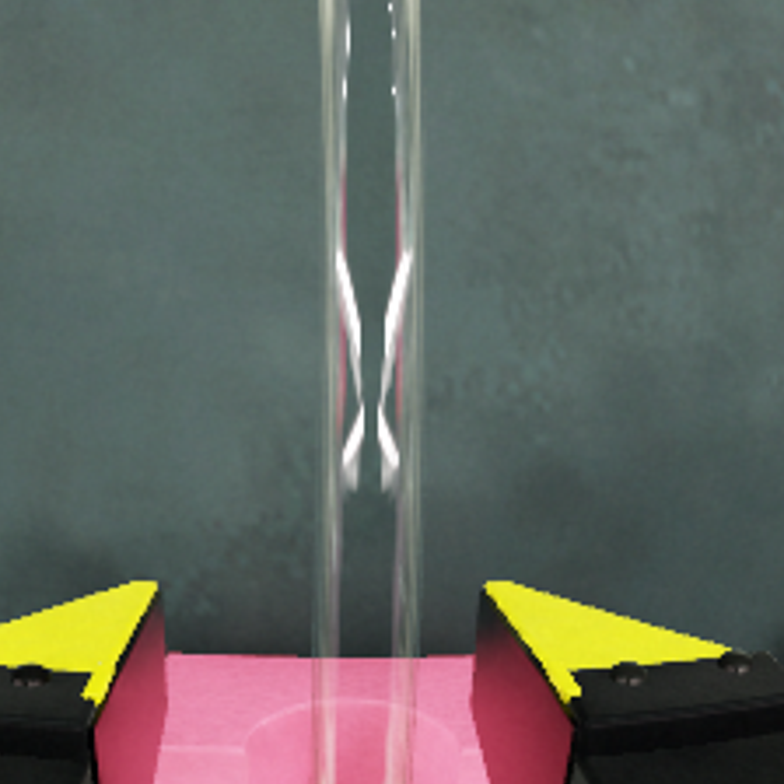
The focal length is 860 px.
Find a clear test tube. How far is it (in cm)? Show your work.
Pixel: (379, 316)
Opposite edges: (315, 358), (426, 359)
Size in pixels = √((426 − 315)² + (359 − 358)²) = 111 px
Actual size ≈ 1.9 cm
Depth = focal length × actual size ÷ size in pixels = 860 × 1.9 ÷ 111 = 14.7 cm
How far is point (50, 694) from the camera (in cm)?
6.7
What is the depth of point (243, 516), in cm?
17.4
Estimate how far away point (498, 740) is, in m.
0.088
